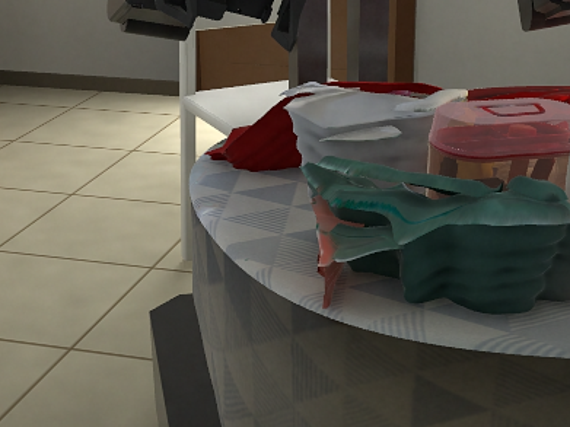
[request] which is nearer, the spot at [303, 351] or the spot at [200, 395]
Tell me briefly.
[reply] The spot at [303, 351].
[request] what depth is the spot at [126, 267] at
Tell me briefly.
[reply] I'd estimate 280 centimeters.
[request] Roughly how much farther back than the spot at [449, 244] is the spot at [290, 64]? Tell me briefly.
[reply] My estimate is 78 centimeters.
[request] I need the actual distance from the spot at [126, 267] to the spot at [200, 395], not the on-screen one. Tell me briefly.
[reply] My estimate is 112 centimeters.
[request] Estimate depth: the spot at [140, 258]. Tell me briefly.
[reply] Approximately 285 centimeters.
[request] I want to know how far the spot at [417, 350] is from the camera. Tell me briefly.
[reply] 88 centimeters from the camera.
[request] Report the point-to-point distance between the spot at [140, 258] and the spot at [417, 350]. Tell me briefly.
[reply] Somewhere around 203 centimeters.
